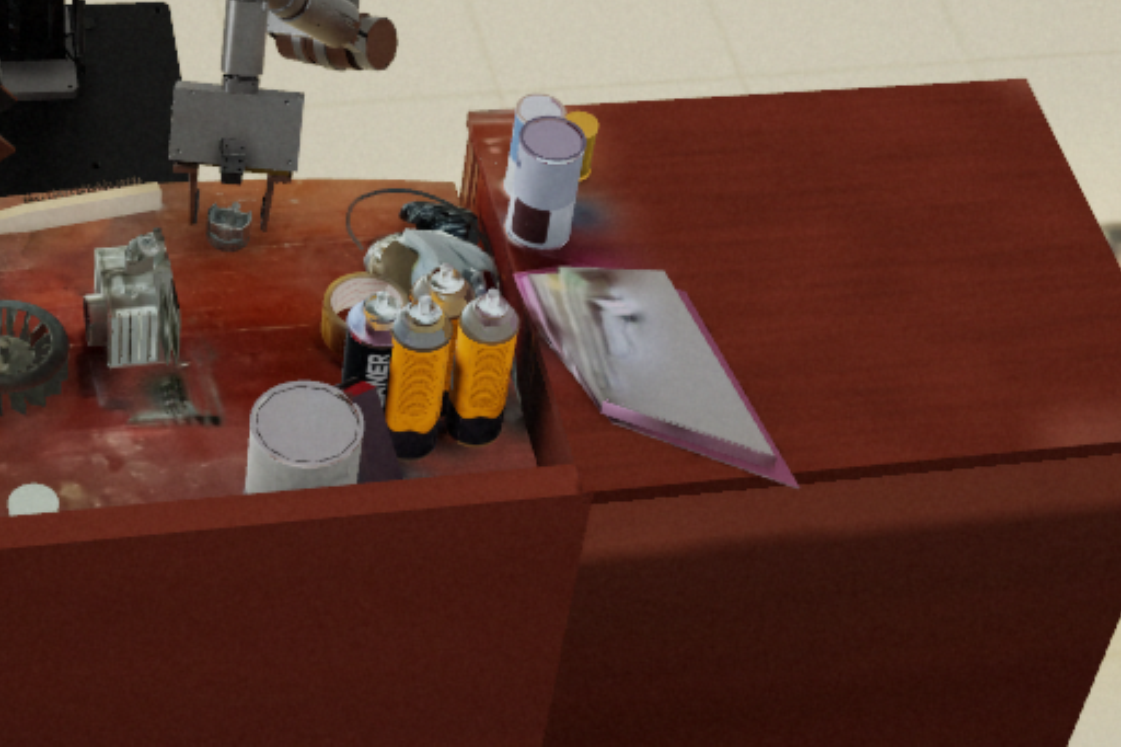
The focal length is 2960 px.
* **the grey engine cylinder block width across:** 0.3 feet
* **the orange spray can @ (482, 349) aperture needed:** 0.2 feet
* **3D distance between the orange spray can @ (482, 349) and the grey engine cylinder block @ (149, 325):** 1.2 feet
